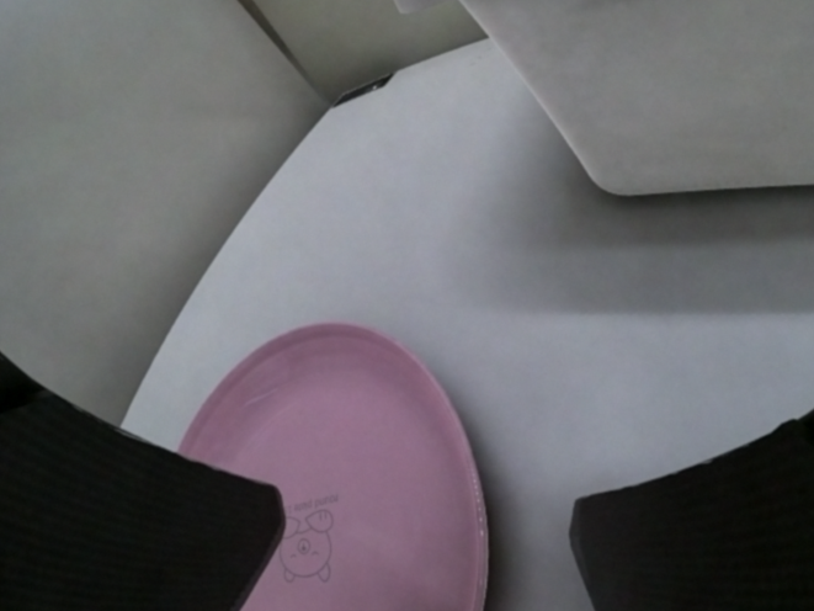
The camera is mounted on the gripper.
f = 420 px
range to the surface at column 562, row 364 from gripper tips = 0.090 meters
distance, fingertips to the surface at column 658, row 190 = 0.151 meters
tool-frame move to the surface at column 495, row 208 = right: 0.024 meters / up: 0.054 meters / forward: 0.161 meters
